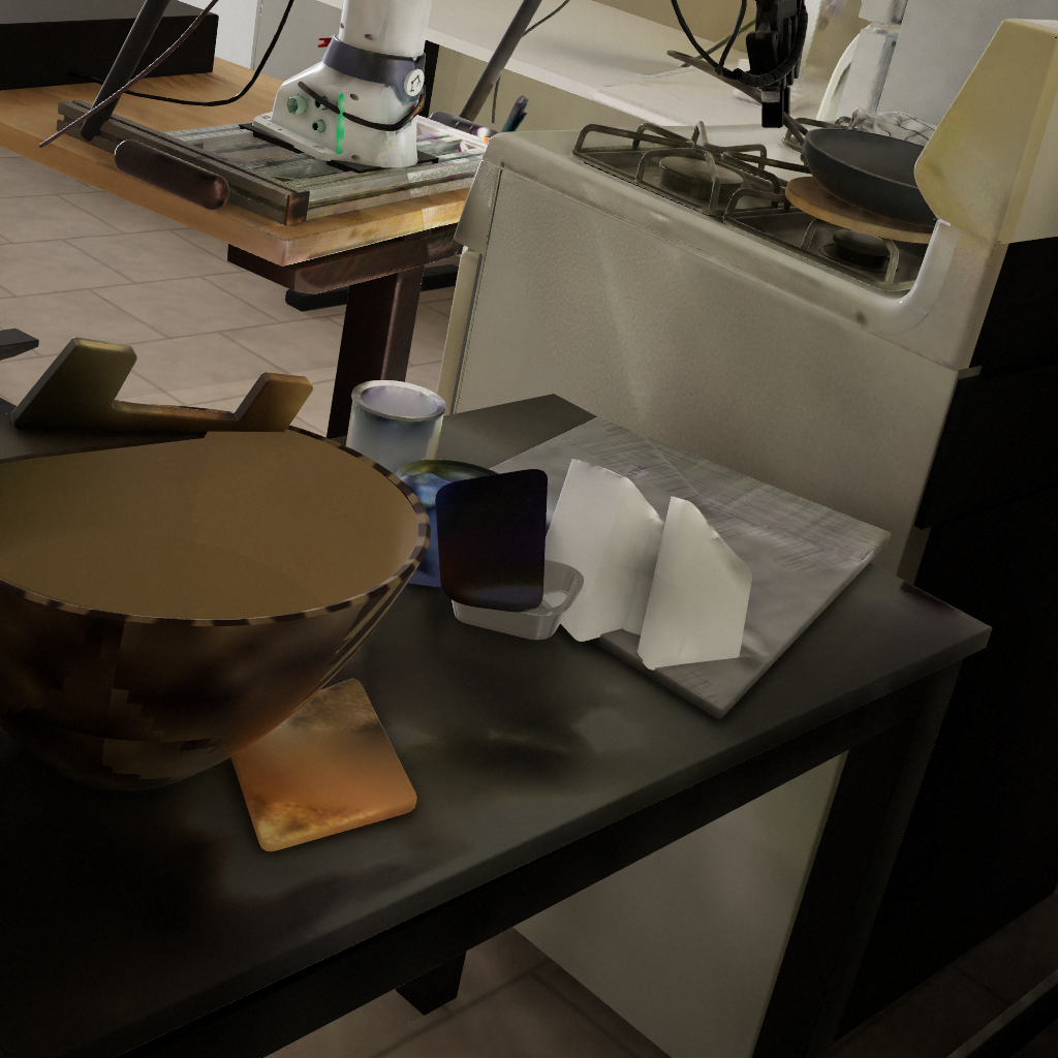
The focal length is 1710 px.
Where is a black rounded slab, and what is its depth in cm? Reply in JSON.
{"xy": [509, 536], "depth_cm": 129.5}
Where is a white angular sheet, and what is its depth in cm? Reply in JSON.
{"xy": [687, 594], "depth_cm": 126.7}
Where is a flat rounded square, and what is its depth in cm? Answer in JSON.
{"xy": [290, 775], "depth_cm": 101.9}
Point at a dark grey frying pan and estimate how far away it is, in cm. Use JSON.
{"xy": [829, 152], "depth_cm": 178.3}
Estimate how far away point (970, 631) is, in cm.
139.2
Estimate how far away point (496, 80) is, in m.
2.60
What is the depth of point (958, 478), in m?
1.58
